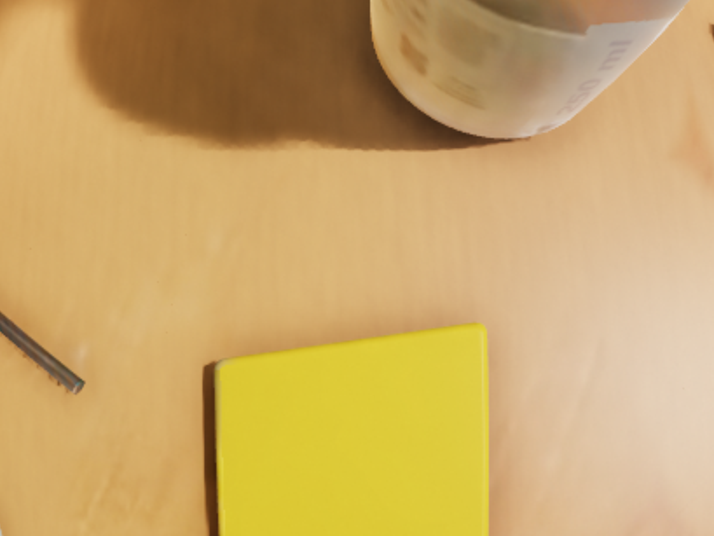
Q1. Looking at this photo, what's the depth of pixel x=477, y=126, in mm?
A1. 146 mm

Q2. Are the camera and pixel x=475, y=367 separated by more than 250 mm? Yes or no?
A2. No

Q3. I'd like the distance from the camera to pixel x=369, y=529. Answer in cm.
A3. 13.0 cm

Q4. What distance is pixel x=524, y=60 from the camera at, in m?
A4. 0.108 m

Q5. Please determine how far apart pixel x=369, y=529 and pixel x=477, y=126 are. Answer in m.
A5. 0.092 m

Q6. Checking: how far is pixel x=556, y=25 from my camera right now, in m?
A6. 0.096 m

